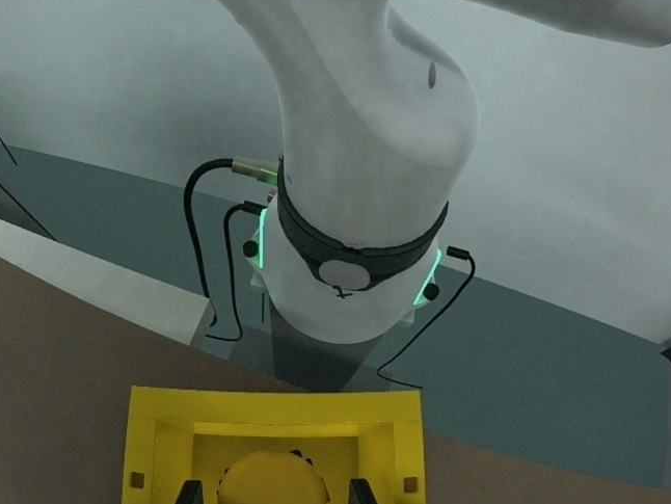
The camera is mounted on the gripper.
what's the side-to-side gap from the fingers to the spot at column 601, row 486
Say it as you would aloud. Eight inches to the right
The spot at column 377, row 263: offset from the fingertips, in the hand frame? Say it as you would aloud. Two inches to the right, four inches up, four inches forward
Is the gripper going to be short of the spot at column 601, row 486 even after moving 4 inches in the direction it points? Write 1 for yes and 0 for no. 0
